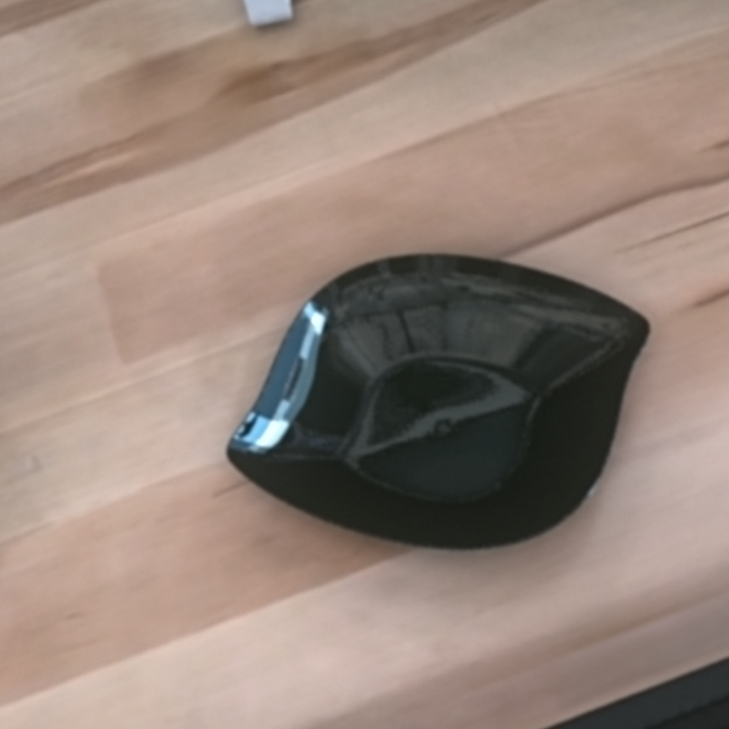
which nearer the point at (382, 267) or the point at (596, 728) - The point at (596, 728).
the point at (233, 191) compared to the point at (562, 484), nearer - The point at (562, 484).
farther from viewpoint the point at (297, 95) vs the point at (89, 676) - The point at (297, 95).
